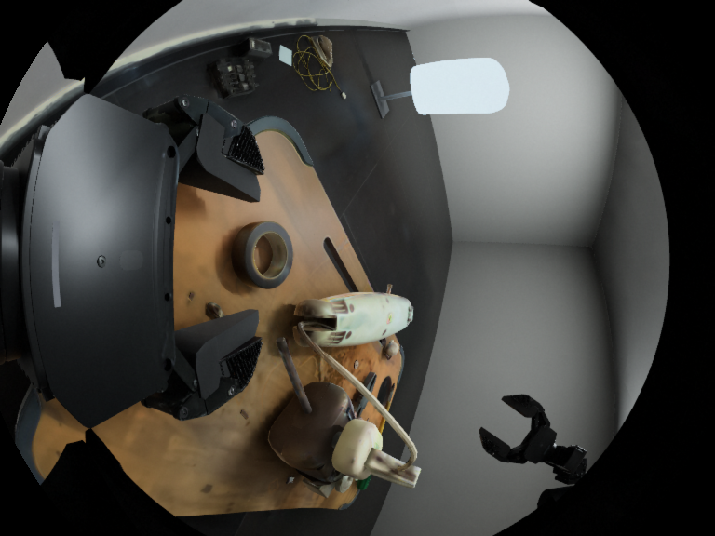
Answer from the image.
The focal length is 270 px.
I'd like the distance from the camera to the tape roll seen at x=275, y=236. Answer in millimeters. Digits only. 220
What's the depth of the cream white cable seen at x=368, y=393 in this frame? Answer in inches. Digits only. 6.5
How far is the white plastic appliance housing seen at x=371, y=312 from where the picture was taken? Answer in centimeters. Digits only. 32.6
